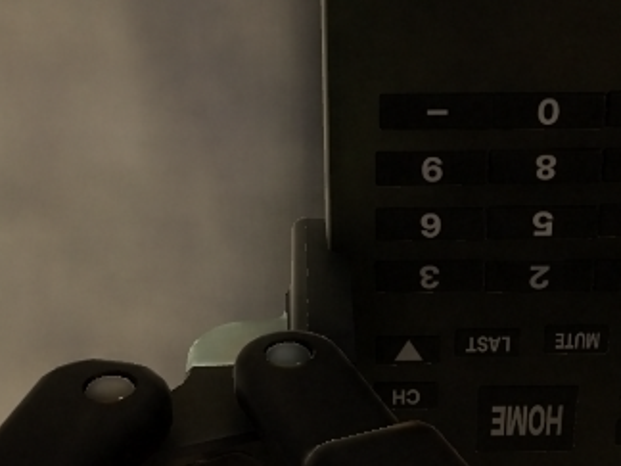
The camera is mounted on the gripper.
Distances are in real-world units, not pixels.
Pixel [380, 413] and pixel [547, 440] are 5.8 centimetres apart.
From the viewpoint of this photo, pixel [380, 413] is 11.0 centimetres away.
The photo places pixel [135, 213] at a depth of 18.1 centimetres.
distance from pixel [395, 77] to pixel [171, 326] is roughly 6.8 centimetres
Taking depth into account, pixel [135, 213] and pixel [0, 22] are 3.5 centimetres apart.
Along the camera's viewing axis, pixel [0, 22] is 16.9 centimetres out.
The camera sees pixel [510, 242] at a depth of 14.9 centimetres.
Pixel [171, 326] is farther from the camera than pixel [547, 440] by 2.8 centimetres.
